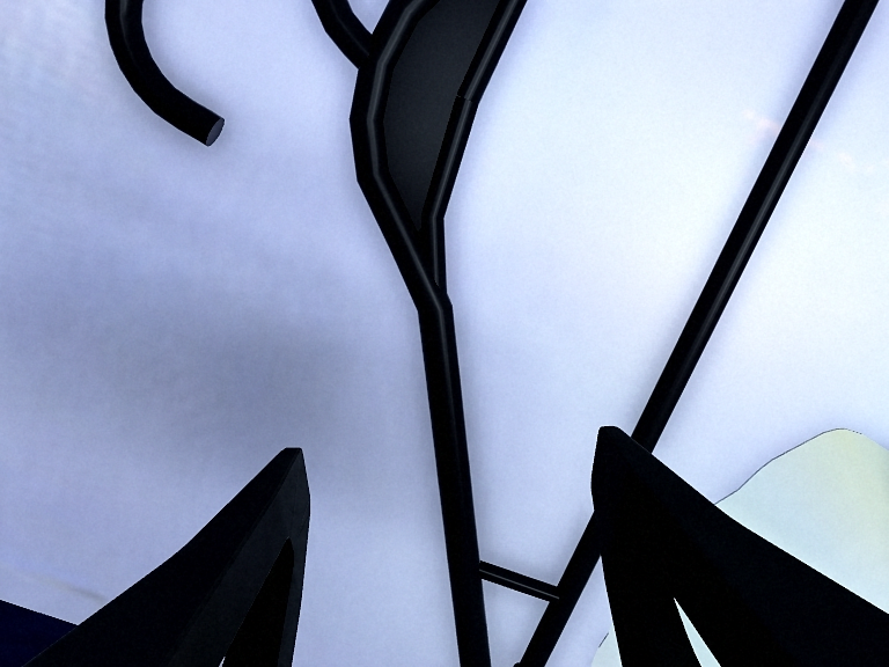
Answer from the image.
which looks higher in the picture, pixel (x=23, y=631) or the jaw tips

The jaw tips.

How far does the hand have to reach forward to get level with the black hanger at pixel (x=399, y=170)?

5.3 in.

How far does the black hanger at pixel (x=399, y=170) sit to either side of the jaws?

0.5 in left.

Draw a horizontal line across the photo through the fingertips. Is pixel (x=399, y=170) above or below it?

Above.

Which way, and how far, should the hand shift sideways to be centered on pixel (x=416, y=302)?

0.4 in left.

